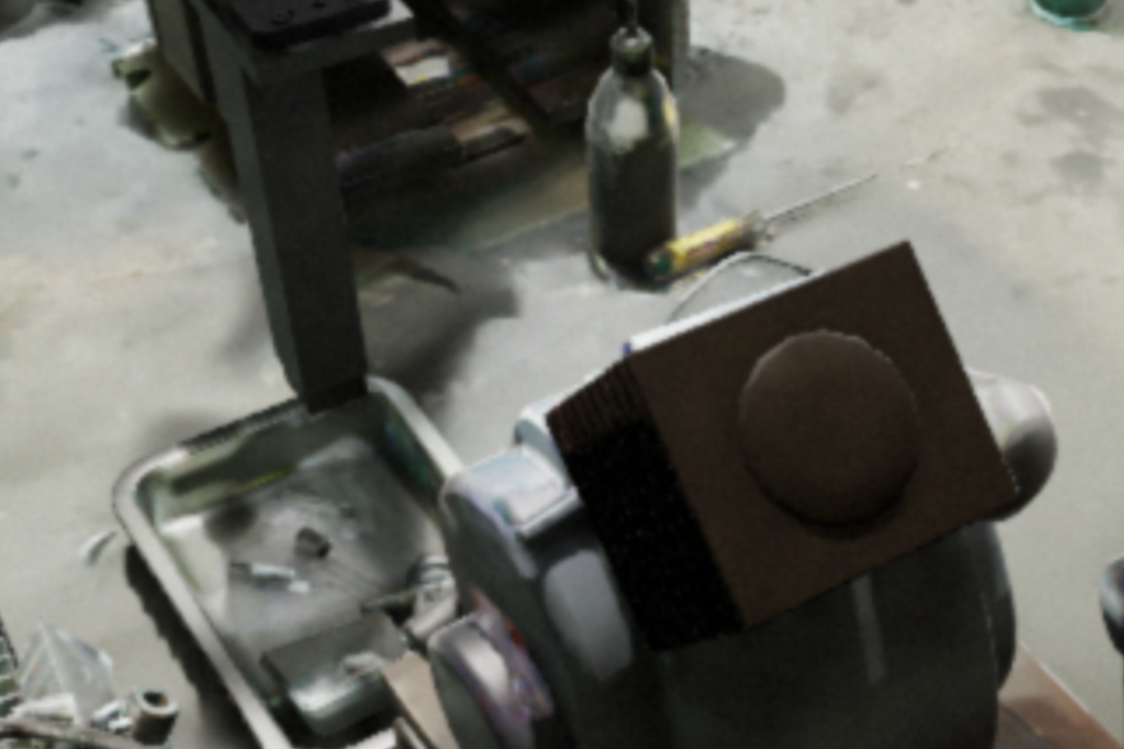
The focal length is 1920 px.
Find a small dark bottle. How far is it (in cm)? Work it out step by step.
Location: (639, 215)
Endpoints: (589, 133), (679, 133)
Span in the image = 679 - 589 = 90 px
True span ≈ 5.8 cm
Depth = focal length · true span / span in the image = 1920 · 5.8 / 90 = 123.7 cm
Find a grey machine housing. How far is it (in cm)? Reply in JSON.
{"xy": [814, 656], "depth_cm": 76.7}
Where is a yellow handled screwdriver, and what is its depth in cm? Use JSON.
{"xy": [677, 257], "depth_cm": 130.2}
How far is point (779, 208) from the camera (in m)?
1.37
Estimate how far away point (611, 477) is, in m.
0.66
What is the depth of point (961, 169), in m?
1.41
